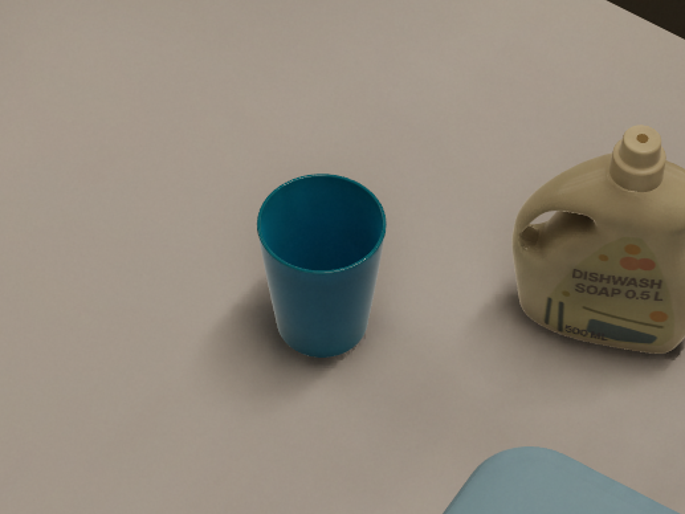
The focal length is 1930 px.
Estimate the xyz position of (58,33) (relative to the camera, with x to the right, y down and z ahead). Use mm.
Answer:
(-108, -85, 741)

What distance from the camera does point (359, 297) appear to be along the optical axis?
0.622 meters

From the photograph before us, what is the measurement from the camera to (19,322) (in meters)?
0.656

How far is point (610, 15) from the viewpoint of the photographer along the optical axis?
748mm

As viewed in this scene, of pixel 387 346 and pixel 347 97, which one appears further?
pixel 347 97

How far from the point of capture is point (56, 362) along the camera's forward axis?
2.118ft

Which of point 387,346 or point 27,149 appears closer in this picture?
point 387,346

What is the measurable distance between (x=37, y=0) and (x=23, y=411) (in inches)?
7.55

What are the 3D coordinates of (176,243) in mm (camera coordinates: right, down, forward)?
(-58, -5, 677)

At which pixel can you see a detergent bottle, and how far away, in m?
(607, 247), 0.608 m

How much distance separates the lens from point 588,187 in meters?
0.600

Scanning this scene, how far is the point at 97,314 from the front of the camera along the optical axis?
2.158 feet

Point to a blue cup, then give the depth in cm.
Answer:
(313,265), 65.6 cm

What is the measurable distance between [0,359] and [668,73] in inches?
10.70

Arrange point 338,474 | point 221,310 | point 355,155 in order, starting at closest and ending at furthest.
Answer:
point 338,474 → point 221,310 → point 355,155

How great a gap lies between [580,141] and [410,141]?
0.206 ft

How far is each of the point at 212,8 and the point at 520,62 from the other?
121 millimetres

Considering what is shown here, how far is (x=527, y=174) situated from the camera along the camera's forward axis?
0.698 m

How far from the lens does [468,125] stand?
2.337ft
